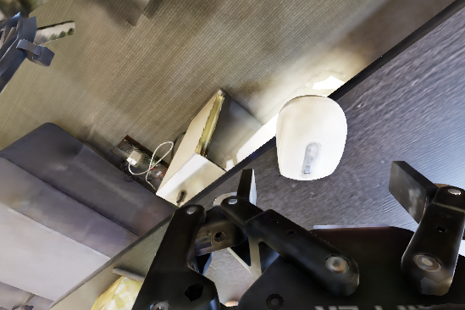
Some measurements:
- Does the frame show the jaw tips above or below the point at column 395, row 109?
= Below
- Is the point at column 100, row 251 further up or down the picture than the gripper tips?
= Down
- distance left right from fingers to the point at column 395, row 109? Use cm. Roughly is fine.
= right: 8
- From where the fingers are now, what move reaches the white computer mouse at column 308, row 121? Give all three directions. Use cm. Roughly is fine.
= left: 0, up: 3, forward: 4
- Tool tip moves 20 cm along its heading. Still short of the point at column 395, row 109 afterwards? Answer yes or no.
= No
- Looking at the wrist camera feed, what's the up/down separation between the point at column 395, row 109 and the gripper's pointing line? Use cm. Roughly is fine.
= up: 3
